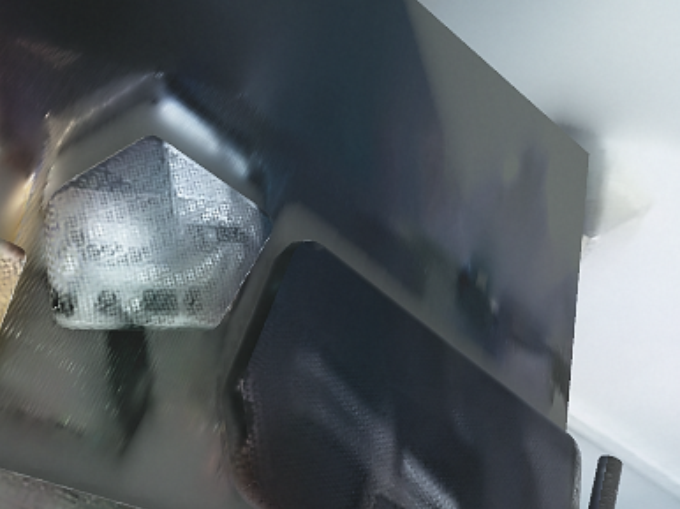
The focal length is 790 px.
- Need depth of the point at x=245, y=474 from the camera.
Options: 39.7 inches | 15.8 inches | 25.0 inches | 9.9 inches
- 9.9 inches
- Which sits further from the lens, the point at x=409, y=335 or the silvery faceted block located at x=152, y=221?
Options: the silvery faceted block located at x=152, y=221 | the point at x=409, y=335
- the point at x=409, y=335
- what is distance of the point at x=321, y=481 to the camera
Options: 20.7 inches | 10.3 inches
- 10.3 inches
